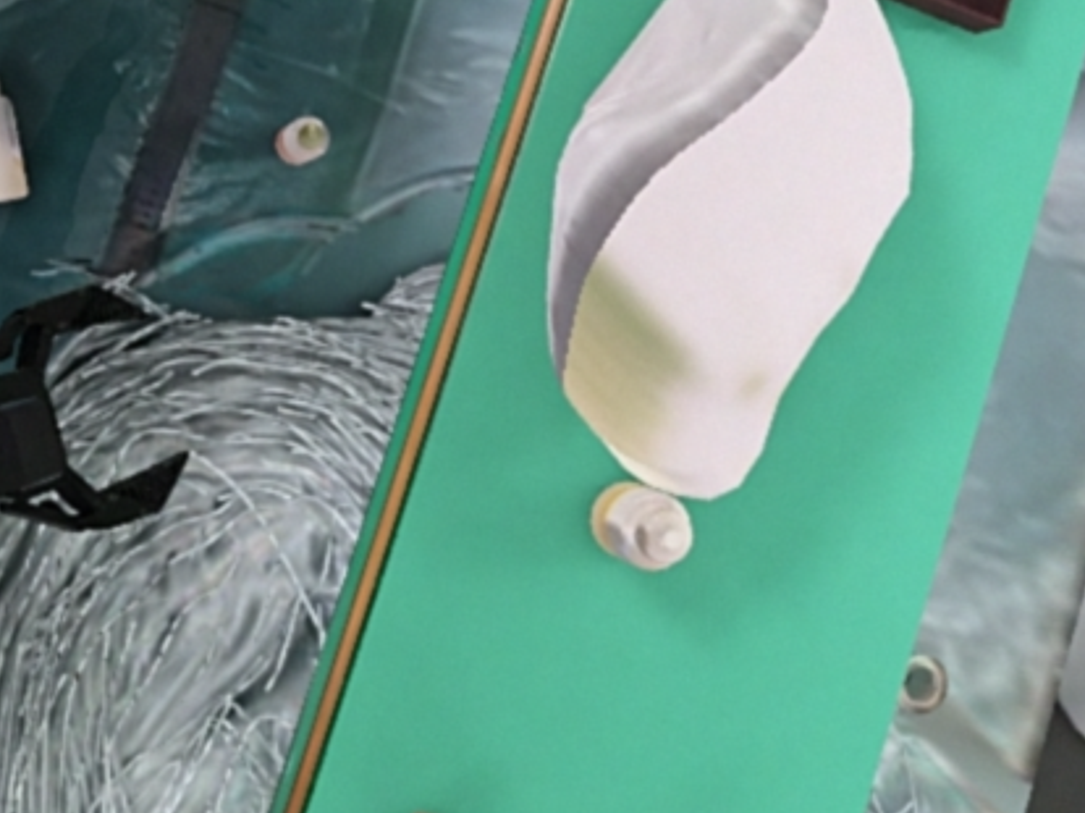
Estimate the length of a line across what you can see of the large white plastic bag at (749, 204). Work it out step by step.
Physical span: about 16.8 cm
Endpoints: (584, 110), (863, 270)
Span in the image = sqrt((863 - 584)^2 + (270 - 110)^2) = 322 px
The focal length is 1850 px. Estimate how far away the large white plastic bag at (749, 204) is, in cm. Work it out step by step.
Depth = focal length * physical span / span in the image = 1850 * 16.8 / 322 = 96.5 cm
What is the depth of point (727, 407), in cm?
95.3
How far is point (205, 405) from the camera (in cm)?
143.7
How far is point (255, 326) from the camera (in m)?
1.484
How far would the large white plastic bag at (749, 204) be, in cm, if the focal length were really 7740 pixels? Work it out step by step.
Depth = focal length * physical span / span in the image = 7740 * 16.8 / 322 = 403.8 cm
